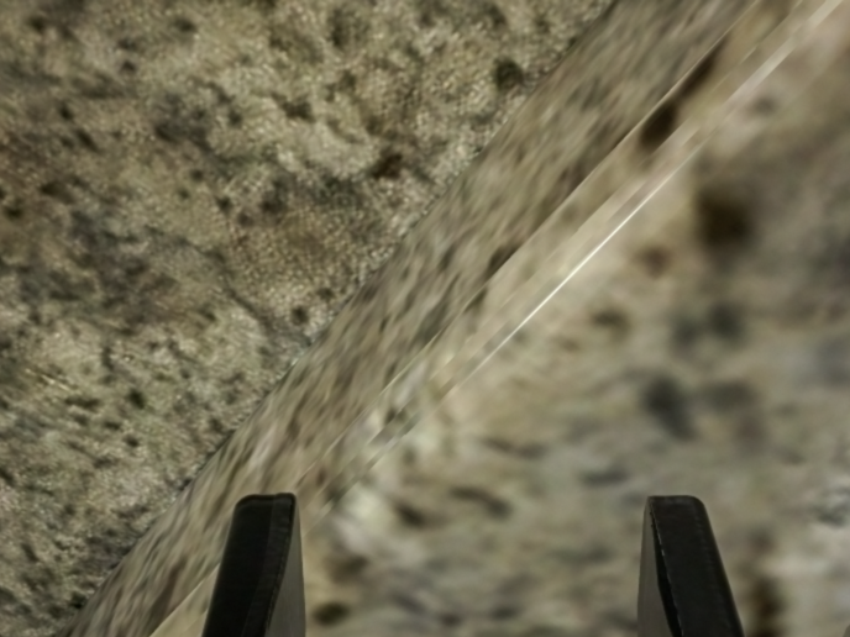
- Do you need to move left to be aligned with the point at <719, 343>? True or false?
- false
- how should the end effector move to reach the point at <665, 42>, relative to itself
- 0.045 metres to the right, then 0.040 metres up, then 0.133 metres forward
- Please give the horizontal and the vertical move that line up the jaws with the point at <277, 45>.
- 0.044 metres to the left, then 0.030 metres up
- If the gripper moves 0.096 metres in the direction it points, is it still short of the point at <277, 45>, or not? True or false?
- true
